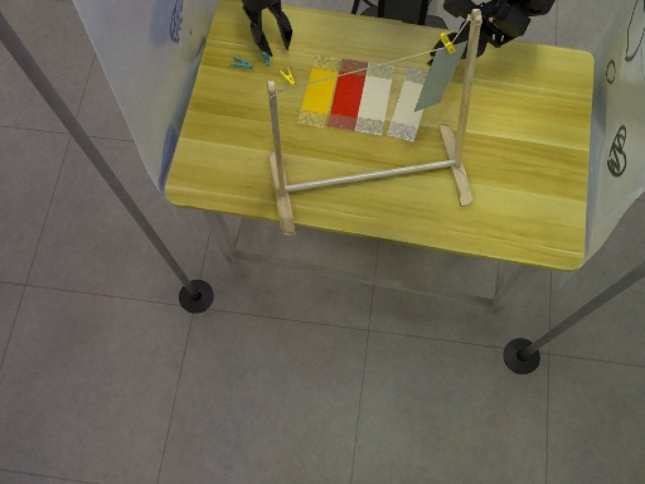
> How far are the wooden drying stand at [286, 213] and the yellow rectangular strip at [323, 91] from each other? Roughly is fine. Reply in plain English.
About 0.4 metres, straight-line.
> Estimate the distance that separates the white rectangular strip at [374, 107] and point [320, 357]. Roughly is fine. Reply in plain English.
Roughly 0.9 metres in a straight line.
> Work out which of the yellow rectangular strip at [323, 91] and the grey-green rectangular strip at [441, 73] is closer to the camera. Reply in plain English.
That's the grey-green rectangular strip.
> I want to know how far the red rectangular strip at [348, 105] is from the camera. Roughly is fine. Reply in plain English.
1.7 metres from the camera.
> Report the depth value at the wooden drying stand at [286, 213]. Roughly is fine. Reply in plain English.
It's about 1.6 metres away.
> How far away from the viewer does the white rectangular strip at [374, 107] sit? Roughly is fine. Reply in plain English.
Roughly 1.7 metres.
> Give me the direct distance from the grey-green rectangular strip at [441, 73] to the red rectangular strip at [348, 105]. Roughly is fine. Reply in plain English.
roughly 0.4 metres
